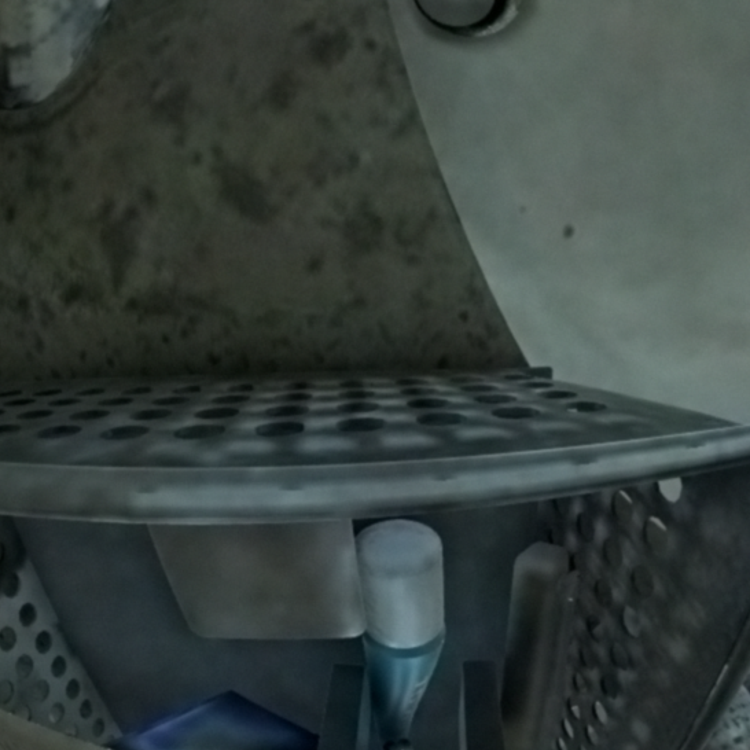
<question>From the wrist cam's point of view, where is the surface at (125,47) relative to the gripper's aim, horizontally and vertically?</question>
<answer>Left by 5.3 cm, then up by 13.8 cm</answer>
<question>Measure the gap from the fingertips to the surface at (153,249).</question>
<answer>Approximately 11.0 cm</answer>
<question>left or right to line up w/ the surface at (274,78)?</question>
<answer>Left</answer>
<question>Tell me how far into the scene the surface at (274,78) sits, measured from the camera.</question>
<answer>Approximately 8.6 cm</answer>
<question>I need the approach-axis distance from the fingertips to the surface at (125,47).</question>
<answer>Approximately 1.0 cm</answer>
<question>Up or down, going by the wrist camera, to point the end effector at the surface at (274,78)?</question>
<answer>Up</answer>
